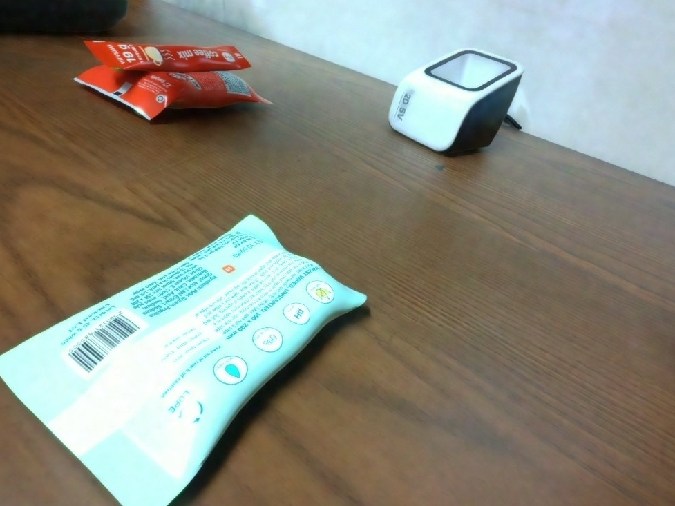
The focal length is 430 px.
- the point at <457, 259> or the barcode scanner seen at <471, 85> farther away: the barcode scanner seen at <471, 85>
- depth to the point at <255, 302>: 18cm
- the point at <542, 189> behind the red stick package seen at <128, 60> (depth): 7cm
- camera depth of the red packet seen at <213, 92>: 40cm
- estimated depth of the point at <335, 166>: 37cm
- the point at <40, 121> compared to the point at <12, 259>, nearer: the point at <12, 259>
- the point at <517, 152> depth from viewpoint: 52cm
